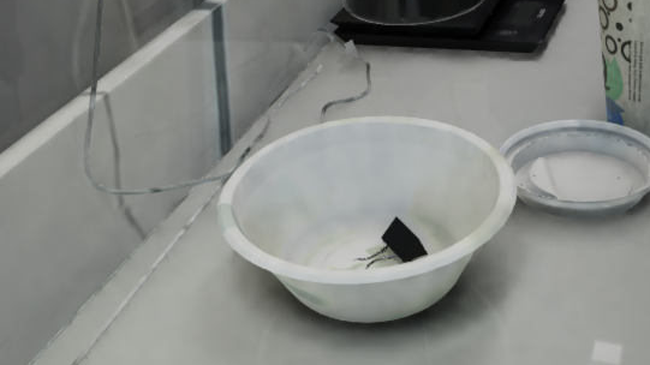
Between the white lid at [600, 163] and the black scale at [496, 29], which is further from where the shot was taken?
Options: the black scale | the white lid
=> the black scale
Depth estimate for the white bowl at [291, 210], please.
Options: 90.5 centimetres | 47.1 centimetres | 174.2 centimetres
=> 47.1 centimetres
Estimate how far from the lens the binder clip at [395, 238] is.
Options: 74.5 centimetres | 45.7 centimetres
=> 45.7 centimetres
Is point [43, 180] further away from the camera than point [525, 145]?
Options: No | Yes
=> No
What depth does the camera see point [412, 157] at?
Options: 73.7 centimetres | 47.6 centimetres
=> 47.6 centimetres
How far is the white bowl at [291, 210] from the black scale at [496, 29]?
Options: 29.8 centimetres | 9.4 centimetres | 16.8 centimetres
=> 29.8 centimetres
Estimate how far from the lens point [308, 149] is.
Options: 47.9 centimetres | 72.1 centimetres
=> 47.9 centimetres
